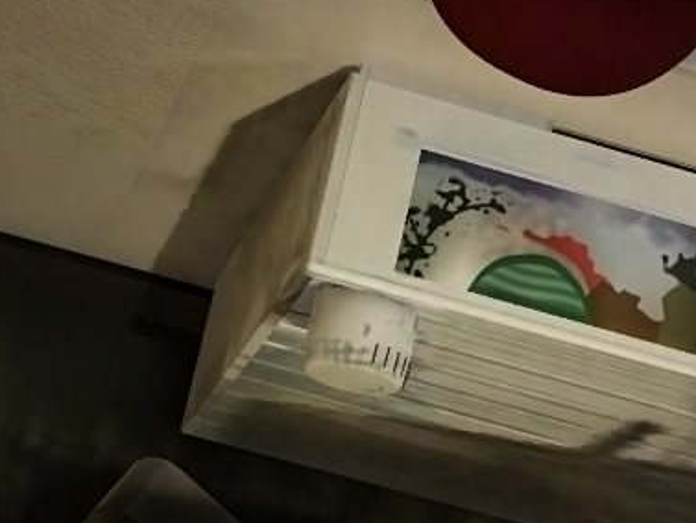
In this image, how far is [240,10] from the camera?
1.728 m

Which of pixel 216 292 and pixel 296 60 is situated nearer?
pixel 296 60

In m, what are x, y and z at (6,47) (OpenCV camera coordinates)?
(-0.209, -0.131, 1.860)

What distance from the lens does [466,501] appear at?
2.162m

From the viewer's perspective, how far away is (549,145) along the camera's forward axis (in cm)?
177.4

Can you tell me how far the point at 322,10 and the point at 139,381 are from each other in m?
0.676

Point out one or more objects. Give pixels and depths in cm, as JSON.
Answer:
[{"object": "small white cylinder", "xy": [364, 342], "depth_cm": 172.8}]

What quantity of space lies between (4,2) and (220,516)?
0.779m

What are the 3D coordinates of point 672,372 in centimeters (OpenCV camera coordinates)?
(18.9, 6.4, 175.7)

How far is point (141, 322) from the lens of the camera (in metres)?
2.332

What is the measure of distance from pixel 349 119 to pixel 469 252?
0.104 meters

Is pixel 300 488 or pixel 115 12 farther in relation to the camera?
pixel 300 488

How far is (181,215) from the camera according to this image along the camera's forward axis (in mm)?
2103

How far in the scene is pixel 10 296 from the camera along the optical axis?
231.5cm

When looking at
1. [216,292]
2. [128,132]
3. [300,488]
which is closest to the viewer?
[128,132]

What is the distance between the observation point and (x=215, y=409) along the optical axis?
2073mm

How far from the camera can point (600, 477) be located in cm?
202.4

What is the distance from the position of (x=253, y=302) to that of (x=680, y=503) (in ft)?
1.104
